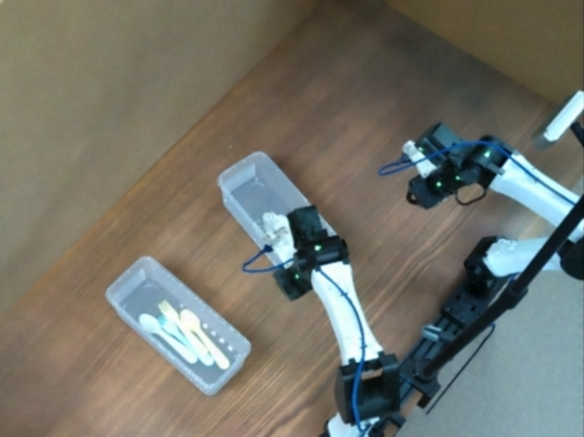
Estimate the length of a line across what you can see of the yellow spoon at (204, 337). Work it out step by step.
Physical size ≈ 16.1 cm
Opposite edges: (182, 311), (228, 366)
Size in the image = √((228 - 182)² + (366 - 311)²) = 72 px
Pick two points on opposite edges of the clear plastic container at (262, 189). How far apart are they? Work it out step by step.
Physical size ≈ 15.1 cm
Opposite edges: (234, 217), (283, 174)
Size in the image = √((283 - 234)² + (217 - 174)²) = 65 px
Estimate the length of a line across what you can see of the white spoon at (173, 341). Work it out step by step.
Physical size ≈ 15.9 cm
Opposite edges: (139, 316), (197, 359)
Size in the image = √((197 - 139)² + (359 - 316)²) = 72 px
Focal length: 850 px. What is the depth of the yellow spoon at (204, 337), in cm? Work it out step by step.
Depth = focal length · physical size / size in the image = 850 · 16.1 / 72 = 190.1 cm
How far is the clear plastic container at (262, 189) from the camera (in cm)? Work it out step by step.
Depth = focal length · physical size / size in the image = 850 · 15.1 / 65 = 197.5 cm
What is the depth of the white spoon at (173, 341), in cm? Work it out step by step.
Depth = focal length · physical size / size in the image = 850 · 15.9 / 72 = 187.7 cm
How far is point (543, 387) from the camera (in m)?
2.556
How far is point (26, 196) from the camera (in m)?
1.636
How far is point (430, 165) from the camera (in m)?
1.660
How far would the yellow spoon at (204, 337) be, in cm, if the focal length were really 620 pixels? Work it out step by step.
Depth = focal length · physical size / size in the image = 620 · 16.1 / 72 = 138.6 cm
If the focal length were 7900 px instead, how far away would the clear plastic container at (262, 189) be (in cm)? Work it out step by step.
Depth = focal length · physical size / size in the image = 7900 · 15.1 / 65 = 1835.2 cm
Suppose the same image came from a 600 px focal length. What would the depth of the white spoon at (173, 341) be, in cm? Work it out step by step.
Depth = focal length · physical size / size in the image = 600 · 15.9 / 72 = 132.5 cm
